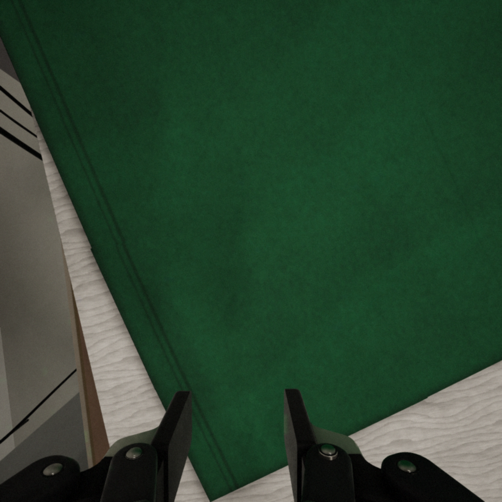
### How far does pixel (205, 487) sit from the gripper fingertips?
around 0.093 m

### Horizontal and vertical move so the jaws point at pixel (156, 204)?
0.049 m to the left, then 0.091 m up

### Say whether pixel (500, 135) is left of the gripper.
no

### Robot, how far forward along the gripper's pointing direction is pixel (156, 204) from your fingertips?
around 0.056 m

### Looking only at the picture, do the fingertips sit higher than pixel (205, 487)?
yes

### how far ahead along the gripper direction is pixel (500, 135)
around 0.058 m

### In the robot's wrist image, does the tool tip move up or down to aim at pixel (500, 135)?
up

